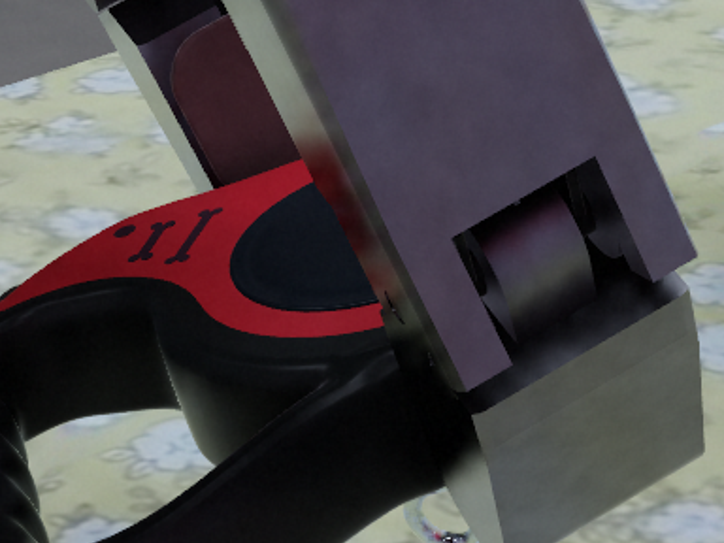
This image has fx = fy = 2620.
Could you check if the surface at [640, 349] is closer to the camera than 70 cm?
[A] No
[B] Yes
B
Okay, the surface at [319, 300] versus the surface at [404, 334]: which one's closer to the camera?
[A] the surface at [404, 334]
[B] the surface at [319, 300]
A
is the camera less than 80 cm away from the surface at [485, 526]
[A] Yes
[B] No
A
